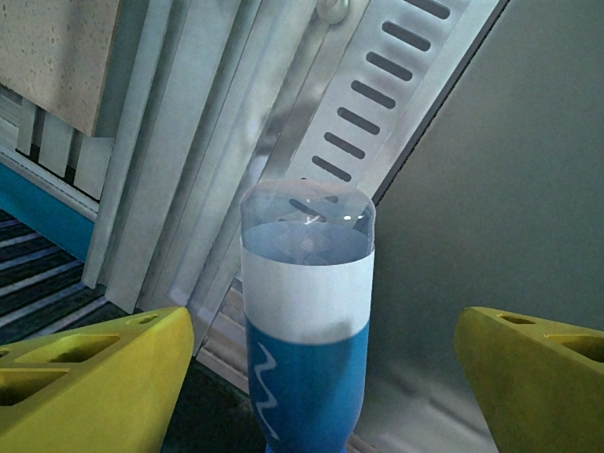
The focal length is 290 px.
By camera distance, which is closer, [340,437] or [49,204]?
[340,437]

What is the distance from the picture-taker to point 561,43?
9.2 cm

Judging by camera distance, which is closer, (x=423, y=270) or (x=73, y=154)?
(x=423, y=270)

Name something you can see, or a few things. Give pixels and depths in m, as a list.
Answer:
- blue bottle (314,368): 0.092 m

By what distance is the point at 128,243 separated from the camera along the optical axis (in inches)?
6.53

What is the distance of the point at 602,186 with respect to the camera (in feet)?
0.327

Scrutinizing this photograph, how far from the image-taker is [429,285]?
0.405 ft

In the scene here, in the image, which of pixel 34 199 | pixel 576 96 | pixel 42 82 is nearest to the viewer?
pixel 576 96

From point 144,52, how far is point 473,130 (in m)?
0.146

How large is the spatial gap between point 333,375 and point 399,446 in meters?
0.095

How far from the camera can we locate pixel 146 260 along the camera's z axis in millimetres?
166

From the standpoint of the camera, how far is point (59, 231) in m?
0.207

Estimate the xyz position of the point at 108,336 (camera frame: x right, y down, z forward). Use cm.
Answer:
(-3.9, 2.2, 5.7)

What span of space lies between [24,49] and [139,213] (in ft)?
0.343

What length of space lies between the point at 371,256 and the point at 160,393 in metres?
0.068

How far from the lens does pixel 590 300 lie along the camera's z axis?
0.360 feet

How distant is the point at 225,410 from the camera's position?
0.160 meters

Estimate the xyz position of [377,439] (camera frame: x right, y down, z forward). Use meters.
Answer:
(0.040, 0.112, 0.152)
